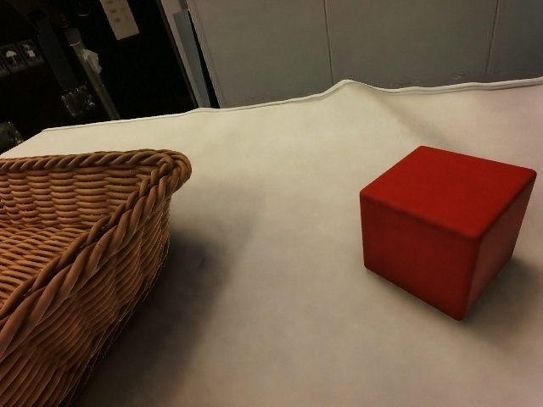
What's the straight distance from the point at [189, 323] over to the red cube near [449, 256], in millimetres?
124 millimeters

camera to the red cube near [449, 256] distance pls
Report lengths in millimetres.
118 millimeters

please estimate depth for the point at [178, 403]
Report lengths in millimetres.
131 millimeters

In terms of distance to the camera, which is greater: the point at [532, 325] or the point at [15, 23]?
the point at [15, 23]

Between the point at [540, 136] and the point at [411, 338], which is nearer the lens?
the point at [411, 338]

